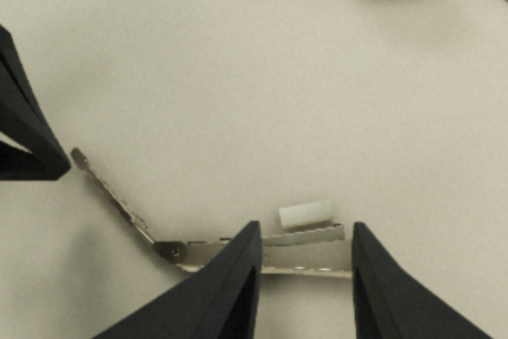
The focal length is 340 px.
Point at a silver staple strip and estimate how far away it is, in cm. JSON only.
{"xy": [304, 216], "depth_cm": 16.2}
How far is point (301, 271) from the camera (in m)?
0.141
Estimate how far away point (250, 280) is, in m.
0.098
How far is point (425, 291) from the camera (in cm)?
6.3
